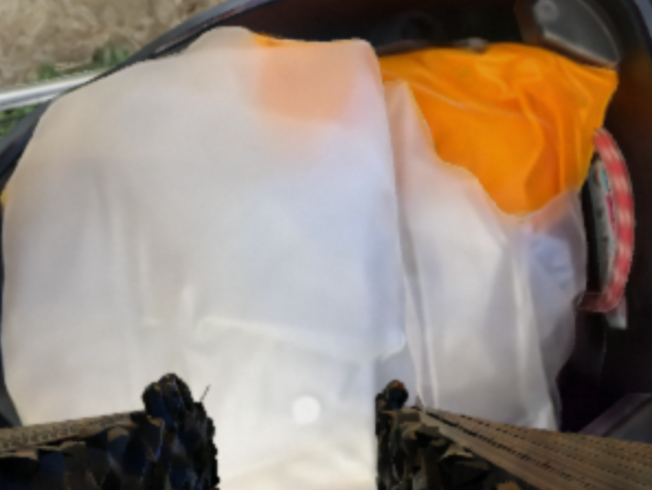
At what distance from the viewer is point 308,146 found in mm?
417

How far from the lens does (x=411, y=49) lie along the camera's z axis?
526 millimetres

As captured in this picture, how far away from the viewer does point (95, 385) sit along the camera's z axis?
418 mm

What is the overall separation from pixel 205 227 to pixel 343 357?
0.287 feet

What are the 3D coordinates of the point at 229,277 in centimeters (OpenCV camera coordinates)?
(-4.4, 1.5, 39.7)

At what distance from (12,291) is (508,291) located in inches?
9.62

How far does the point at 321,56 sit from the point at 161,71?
8.6cm

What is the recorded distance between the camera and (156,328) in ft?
1.34

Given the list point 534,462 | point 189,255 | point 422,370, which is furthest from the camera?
point 422,370

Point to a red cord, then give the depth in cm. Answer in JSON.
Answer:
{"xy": [606, 220], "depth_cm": 49.1}

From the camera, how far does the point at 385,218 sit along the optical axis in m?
0.41

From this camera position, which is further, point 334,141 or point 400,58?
point 400,58

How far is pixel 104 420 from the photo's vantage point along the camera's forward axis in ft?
0.23

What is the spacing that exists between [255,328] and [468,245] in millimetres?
110

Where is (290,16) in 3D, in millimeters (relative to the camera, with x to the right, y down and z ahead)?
(-20, -128, 500)

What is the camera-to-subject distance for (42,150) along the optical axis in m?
0.46

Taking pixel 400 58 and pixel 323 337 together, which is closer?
pixel 323 337

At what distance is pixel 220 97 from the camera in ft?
1.43
